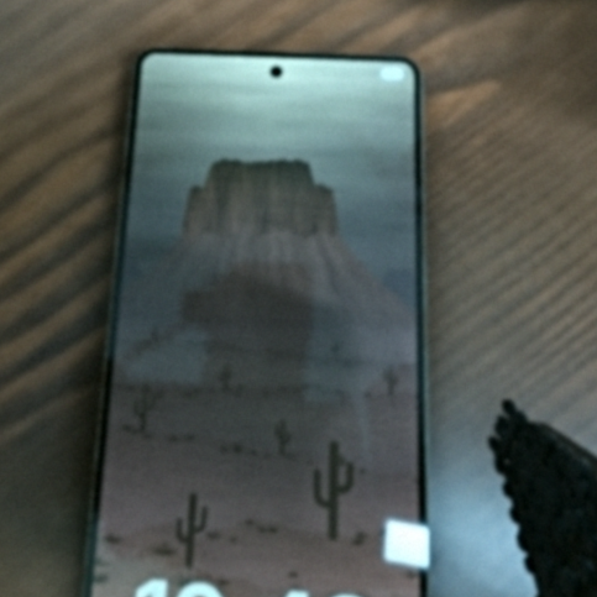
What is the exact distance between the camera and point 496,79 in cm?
14.4

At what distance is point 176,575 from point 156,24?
0.141 metres

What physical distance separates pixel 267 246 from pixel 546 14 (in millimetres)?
106

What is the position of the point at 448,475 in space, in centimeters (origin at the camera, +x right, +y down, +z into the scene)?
(3.4, 4.0, 14.2)

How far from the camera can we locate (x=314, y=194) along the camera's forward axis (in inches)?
5.09

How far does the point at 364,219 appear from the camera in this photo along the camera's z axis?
0.429 feet

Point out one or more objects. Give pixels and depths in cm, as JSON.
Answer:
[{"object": "phone", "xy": [207, 564], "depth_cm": 12.7}]

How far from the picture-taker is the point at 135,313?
0.125 metres

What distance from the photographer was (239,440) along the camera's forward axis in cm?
12.7

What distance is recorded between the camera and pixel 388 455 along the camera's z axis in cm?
13.1

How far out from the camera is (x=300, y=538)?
0.423ft

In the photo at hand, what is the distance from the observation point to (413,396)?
0.132 m

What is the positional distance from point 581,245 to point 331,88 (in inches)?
3.04

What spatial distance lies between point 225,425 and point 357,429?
0.101 ft

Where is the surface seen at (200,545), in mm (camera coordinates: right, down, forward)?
(-24, 53, 127)

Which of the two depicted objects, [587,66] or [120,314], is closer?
[120,314]
